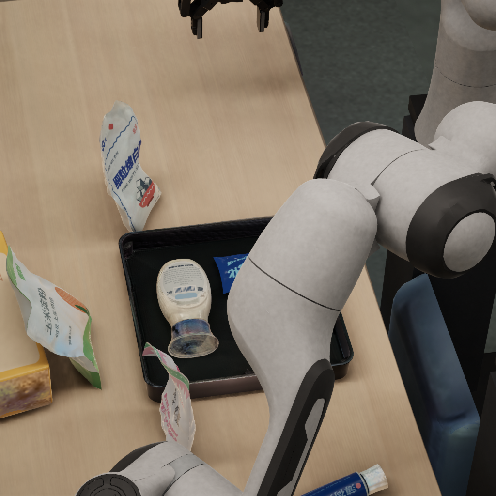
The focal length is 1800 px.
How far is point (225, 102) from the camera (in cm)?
272.1
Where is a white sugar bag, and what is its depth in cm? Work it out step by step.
Position in the image: (124, 127)
Opposite edges: (108, 112), (144, 224)
Size in the image = √((144 - 108)² + (224 - 112)²) = 118 px
True size ≈ 17.0 cm
Depth = focal length × true size / size in the image = 1800 × 17.0 / 118 = 259.3 cm
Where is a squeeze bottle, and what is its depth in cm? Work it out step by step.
Position in the image: (183, 292)
Opposite edges: (162, 312), (211, 304)
Size in the image = √((211 - 162)² + (312 - 304)²) = 50 px
True size ≈ 6.6 cm
Depth = focal length × true size / size in the image = 1800 × 6.6 / 50 = 237.6 cm
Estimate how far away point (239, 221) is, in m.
2.502
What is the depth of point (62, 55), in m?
2.784
